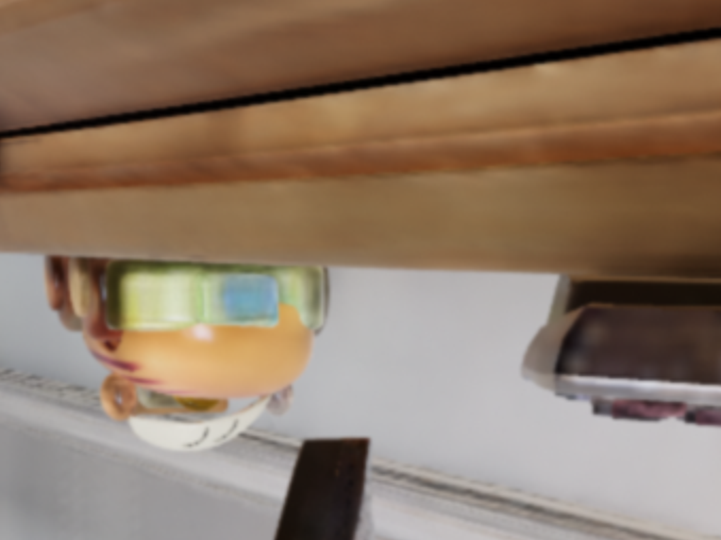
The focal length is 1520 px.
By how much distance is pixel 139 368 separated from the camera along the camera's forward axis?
21.13 inches

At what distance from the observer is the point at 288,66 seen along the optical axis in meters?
0.344

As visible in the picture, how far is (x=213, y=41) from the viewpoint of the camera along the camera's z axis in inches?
13.89

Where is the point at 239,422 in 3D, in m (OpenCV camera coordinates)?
(-0.044, 0.056, 0.559)

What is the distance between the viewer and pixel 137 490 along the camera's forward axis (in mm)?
1005

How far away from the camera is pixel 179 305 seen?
517 millimetres

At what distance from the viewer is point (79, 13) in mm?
382

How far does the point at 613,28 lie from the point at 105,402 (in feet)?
1.124

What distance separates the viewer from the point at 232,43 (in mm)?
348

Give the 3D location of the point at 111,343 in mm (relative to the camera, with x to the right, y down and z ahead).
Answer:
(-90, 26, 555)

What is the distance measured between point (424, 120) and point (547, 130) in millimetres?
38

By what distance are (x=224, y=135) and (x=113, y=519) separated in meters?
0.706

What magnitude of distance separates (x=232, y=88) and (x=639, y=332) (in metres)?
0.211

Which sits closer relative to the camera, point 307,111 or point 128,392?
point 307,111

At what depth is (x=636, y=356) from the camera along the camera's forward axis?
0.178 m

